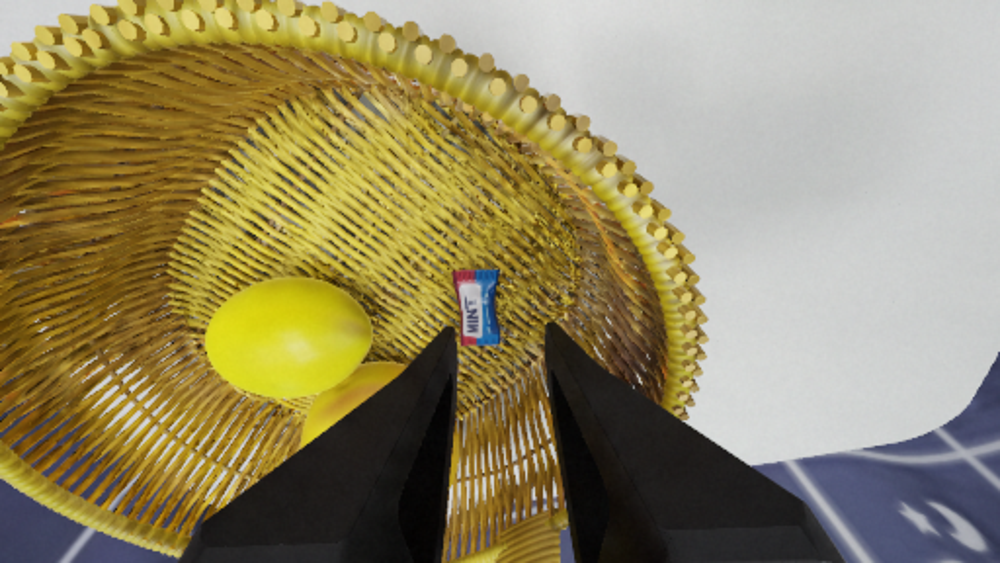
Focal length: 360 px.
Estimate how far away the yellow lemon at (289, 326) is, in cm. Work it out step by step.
Physical span ≈ 5.2 cm
Endpoints: (289, 277), (289, 398)
Span in pixels = 398 - 277 = 121 px
Distance = focal length · physical span / span in pixels = 360 · 5.2 / 121 = 15.5 cm
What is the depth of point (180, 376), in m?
0.206
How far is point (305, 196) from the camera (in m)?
0.166
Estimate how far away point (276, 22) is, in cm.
6.6
